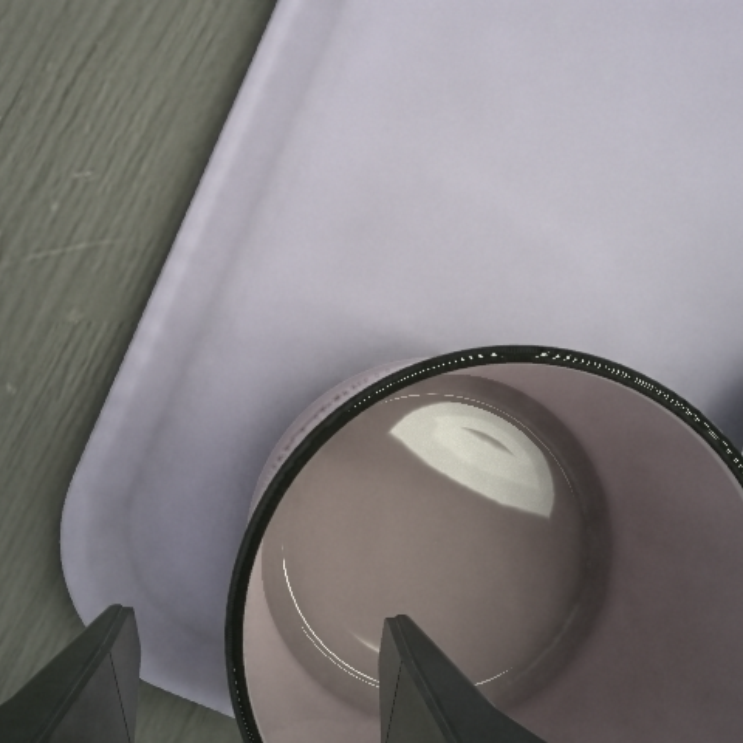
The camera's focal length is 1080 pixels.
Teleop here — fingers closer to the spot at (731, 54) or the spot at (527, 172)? the spot at (527, 172)
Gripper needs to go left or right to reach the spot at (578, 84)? right
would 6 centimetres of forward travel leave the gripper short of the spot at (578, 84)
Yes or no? yes
